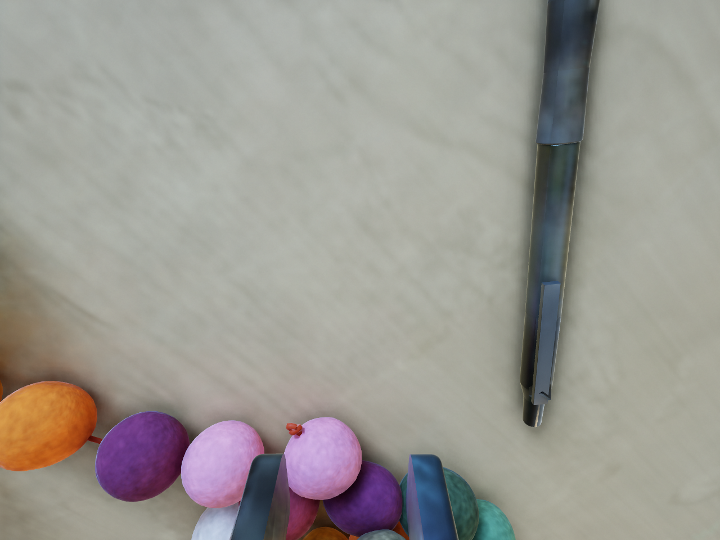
What's the 3D distance the pen at [555, 134] to the surface at [562, 296]?
(a) 3.1 cm
(b) 4.6 cm
(b) 4.6 cm
Does the camera see the surface at [363, 343] from a shorter distance than the surface at [408, 5]?
(a) No
(b) Yes
(a) No
How far do you reckon the surface at [102, 247] is from the surface at [66, 169]?
(a) 4.9 cm
(b) 10.9 cm
(c) 1.0 cm
(d) 2.3 cm
(d) 2.3 cm
Please estimate how far the surface at [376, 396] lies from the surface at [593, 442].
(a) 8.6 cm
(b) 13.5 cm
(c) 3.5 cm
(d) 5.5 cm
(a) 8.6 cm
Out of the surface at [593, 442] and the pen at [555, 134], which one is the farther away?
(a) the pen at [555, 134]
(b) the surface at [593, 442]
(b) the surface at [593, 442]
I wonder if the surface at [376, 396] is further away from the camera than the surface at [562, 296].
(a) Yes
(b) No
(a) Yes
Could you check if the surface at [102, 247] is closer to the camera than 5 cm?
(a) No
(b) Yes
(a) No
How far does the surface at [66, 169] lie from the point of view of this shot?
(a) 23.8 cm
(b) 15.5 cm
(c) 10.1 cm
(c) 10.1 cm
